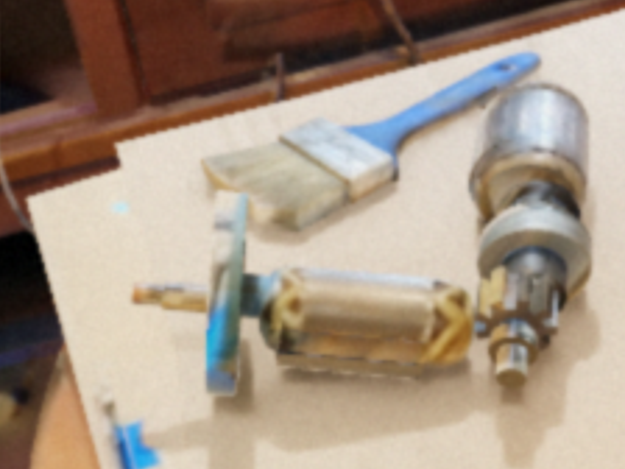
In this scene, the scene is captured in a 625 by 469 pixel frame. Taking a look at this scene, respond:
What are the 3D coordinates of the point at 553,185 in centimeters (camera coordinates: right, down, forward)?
(10.3, -2.0, 40.2)

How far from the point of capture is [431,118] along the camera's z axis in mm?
519

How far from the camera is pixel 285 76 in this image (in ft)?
2.326

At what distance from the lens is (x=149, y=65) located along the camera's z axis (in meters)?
0.691

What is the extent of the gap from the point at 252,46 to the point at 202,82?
4.8 centimetres

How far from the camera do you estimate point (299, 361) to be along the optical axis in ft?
1.176

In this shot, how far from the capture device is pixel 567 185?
16.21 inches

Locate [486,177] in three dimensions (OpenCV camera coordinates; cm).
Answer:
(7.7, -2.5, 41.8)

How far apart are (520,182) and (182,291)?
162mm

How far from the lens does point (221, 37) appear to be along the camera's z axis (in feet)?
2.277

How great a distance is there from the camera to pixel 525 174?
41.3 cm

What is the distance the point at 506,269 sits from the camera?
0.376 m
